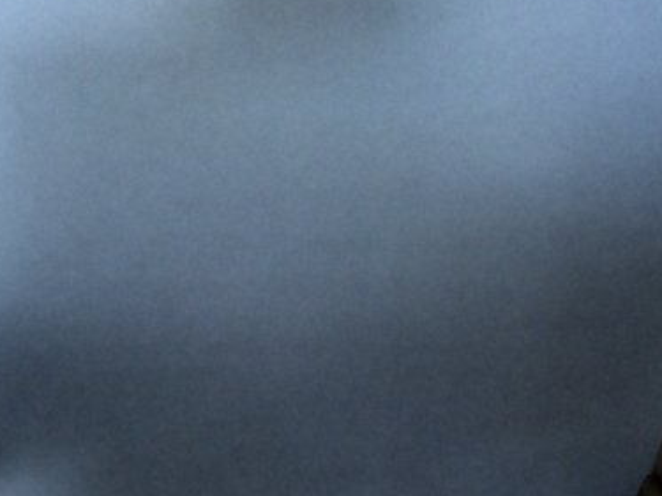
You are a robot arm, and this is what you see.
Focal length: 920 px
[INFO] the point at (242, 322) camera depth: 7.4 centimeters.
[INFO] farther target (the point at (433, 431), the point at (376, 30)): The point at (433, 431).
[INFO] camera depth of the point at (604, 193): 6.9 centimeters.
